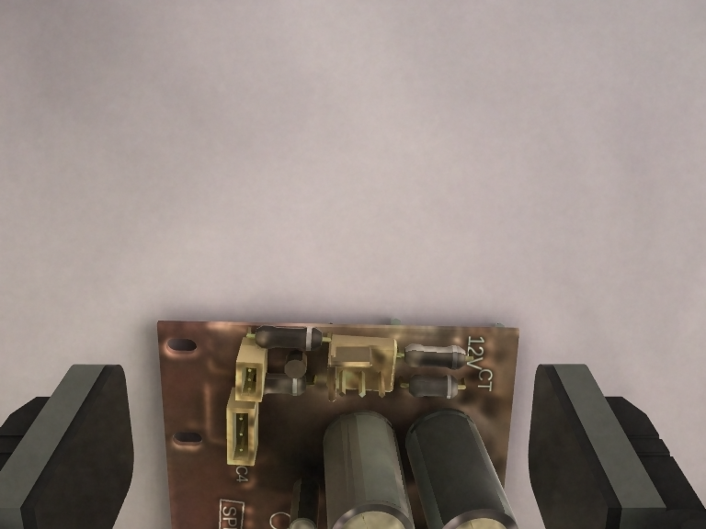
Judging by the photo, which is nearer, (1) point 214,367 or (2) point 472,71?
(2) point 472,71

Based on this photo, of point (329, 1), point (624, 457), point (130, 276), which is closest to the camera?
point (624, 457)

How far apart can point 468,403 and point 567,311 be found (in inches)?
1.16

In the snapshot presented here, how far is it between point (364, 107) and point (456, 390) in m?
0.062

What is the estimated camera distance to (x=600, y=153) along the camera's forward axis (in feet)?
0.543

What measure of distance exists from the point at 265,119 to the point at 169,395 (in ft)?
0.212

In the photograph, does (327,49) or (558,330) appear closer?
(327,49)

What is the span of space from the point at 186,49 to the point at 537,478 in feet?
0.329

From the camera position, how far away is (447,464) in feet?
0.544

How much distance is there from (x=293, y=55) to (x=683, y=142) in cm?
7.9

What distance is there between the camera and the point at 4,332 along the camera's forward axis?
182 millimetres

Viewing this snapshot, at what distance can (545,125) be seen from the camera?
16.4 centimetres

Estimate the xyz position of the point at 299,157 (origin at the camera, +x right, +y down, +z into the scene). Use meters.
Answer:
(-0.011, -0.021, 0.166)

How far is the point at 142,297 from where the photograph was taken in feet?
0.585

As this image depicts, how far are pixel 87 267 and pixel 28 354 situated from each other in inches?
1.02

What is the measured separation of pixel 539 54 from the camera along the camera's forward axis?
15.8cm

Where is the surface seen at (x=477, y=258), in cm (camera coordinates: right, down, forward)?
(2.6, -0.1, 17.4)

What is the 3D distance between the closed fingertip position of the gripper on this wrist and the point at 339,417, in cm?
5.2

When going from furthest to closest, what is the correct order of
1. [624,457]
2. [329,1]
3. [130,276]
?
1. [130,276]
2. [329,1]
3. [624,457]

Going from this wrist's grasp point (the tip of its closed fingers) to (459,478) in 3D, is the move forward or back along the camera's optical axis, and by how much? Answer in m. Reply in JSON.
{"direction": "forward", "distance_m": 0.030}

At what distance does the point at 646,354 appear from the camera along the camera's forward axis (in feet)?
0.599

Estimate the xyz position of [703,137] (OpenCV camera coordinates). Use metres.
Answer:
(0.069, -0.025, 0.164)

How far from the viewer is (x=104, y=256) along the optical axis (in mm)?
175

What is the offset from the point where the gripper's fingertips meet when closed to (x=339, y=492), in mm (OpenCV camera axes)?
(1, 20, 28)

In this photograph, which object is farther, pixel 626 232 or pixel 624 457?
pixel 626 232

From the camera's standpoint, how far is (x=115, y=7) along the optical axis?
0.156m

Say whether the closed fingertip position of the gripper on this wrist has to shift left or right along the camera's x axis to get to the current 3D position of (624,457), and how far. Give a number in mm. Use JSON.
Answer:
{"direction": "right", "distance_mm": 37}
